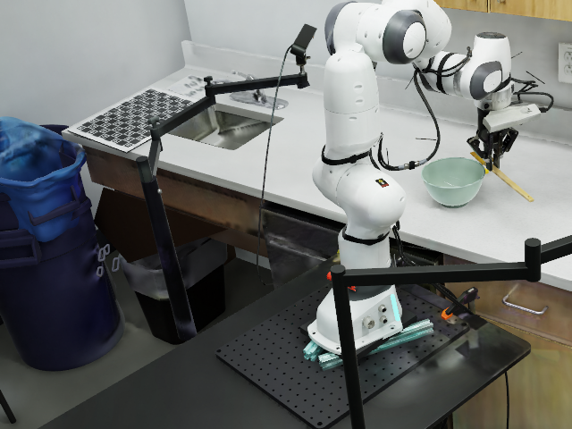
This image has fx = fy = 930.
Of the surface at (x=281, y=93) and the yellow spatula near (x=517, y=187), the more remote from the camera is the surface at (x=281, y=93).
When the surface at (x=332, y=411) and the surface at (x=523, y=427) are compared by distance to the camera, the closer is the surface at (x=332, y=411).
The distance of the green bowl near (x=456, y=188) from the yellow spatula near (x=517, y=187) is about 0.17 m.
